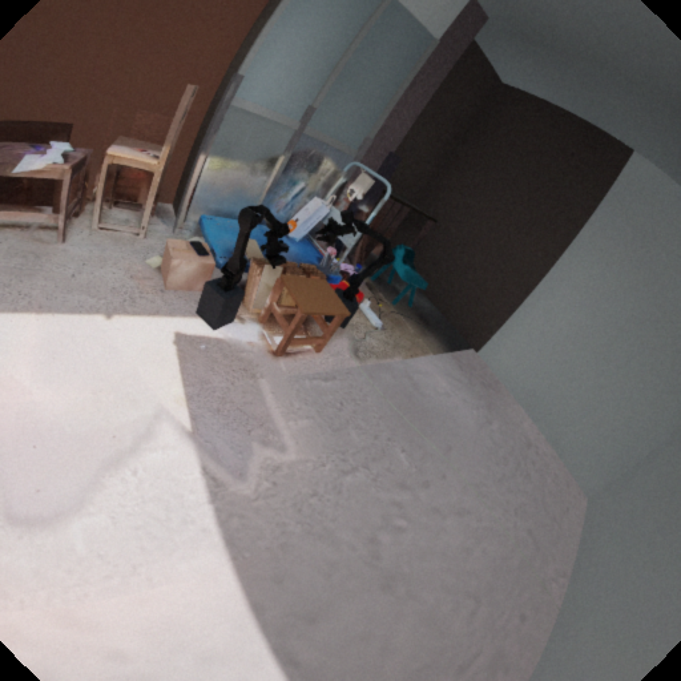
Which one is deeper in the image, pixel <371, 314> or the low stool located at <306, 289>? pixel <371, 314>
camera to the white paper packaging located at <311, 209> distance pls around 6.7 feet
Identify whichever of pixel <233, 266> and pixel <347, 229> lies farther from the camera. pixel <347, 229>
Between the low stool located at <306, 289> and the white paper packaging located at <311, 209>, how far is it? around 2.9 feet
